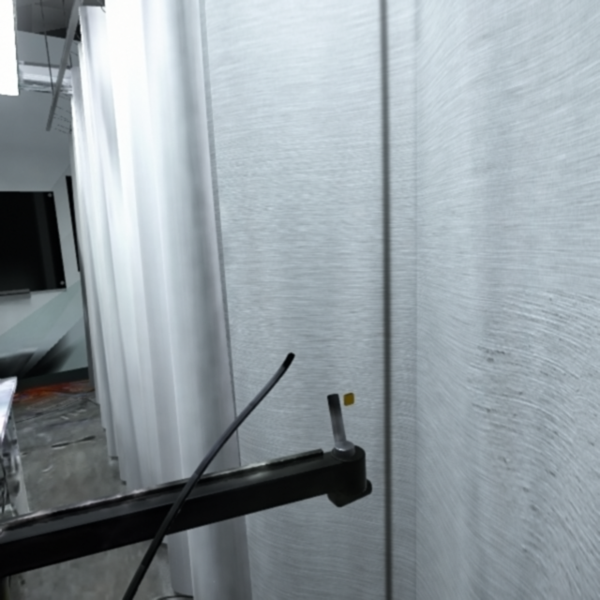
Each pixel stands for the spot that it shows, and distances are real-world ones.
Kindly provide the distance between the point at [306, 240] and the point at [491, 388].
32.3 centimetres
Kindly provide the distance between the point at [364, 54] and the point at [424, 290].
32.0 centimetres
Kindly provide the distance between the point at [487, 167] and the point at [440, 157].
9.3 centimetres
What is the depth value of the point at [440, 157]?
47.1 centimetres
